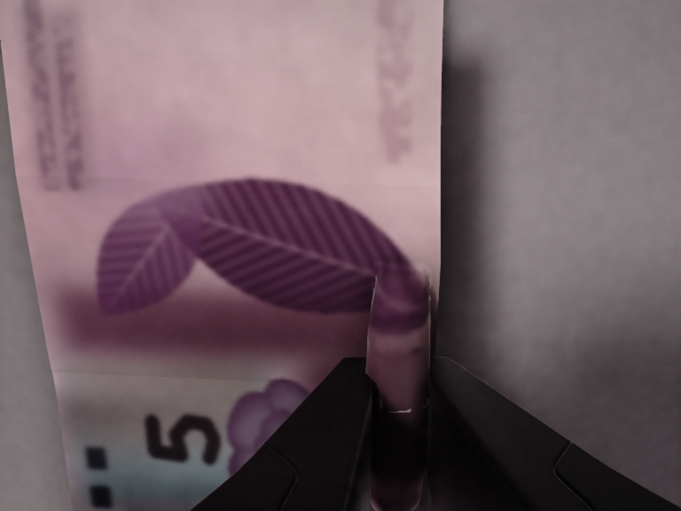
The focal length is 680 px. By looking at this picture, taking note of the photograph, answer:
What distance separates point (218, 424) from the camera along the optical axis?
11.7 centimetres

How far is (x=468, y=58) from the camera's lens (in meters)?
0.12

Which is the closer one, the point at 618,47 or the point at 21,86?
the point at 21,86

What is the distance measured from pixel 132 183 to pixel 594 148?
0.279 ft

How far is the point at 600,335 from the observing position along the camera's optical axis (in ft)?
0.47

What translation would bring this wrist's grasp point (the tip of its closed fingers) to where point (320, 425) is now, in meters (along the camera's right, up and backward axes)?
(-0.010, 0.001, 0.030)

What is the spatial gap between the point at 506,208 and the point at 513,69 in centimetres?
2.6

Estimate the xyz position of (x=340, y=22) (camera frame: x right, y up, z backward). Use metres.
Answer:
(0.000, 0.033, -0.095)

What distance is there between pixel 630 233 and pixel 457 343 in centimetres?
4.1

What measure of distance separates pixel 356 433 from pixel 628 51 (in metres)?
0.09

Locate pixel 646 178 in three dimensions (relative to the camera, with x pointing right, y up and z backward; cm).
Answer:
(6.0, 1.5, -13.2)

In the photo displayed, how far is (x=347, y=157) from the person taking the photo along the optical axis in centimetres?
9.9

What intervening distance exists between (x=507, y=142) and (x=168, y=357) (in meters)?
0.07

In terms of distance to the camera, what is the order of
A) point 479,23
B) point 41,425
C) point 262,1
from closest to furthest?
point 262,1
point 479,23
point 41,425

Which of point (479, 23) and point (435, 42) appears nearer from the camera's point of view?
point (435, 42)

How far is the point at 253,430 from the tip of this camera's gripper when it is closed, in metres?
0.03

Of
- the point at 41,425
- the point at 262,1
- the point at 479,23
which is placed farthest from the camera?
the point at 41,425

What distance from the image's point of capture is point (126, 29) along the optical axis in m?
0.10

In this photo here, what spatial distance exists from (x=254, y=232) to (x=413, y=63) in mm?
34

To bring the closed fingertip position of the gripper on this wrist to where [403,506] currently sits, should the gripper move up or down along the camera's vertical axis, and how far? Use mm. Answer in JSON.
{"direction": "down", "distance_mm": 17}

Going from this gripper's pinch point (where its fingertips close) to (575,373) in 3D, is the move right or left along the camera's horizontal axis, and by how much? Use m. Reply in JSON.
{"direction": "right", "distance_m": 0.042}

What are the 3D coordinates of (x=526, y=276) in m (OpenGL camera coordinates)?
(0.037, -0.004, -0.137)

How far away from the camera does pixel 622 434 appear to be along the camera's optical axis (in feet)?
0.49

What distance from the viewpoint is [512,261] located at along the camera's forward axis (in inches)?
5.36

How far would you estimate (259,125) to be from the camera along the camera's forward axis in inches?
3.90

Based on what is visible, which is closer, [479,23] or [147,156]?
[147,156]

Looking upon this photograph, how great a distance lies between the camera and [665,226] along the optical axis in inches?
5.33
